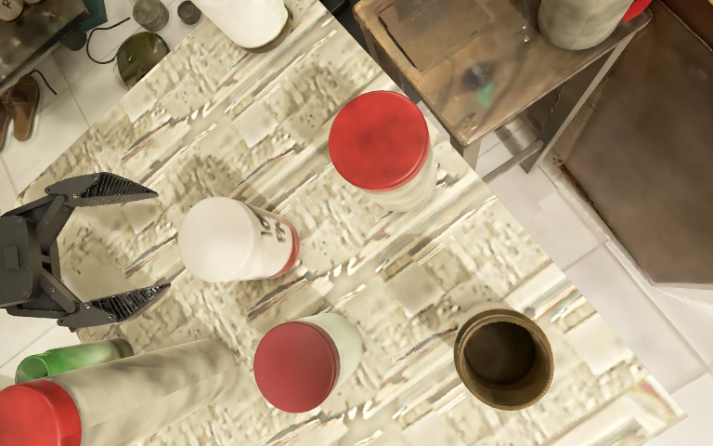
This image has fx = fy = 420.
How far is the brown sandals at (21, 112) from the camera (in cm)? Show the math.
Actual size ≈ 28.2 cm
Edge pixels: (18, 140), (26, 75)
Size in pixels = √((26 − 18)² + (140 − 75)²) = 65 px
Distance from the camera = focal length × actual size ÷ size in pixels = 420 × 28.2 ÷ 65 = 182.2 cm
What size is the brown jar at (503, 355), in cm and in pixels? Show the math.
Actual size ≈ 8.5 cm
Edge pixels: (477, 398), (527, 317)
Size in pixels = √((527 − 477)² + (398 − 317)²) = 95 px
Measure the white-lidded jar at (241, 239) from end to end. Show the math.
Actual size ≈ 15.3 cm
Edge pixels: (177, 239), (298, 239)
Size in pixels = 298 − 177 = 121 px
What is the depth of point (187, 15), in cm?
161.1
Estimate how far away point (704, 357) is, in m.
1.111
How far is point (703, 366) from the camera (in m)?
1.109
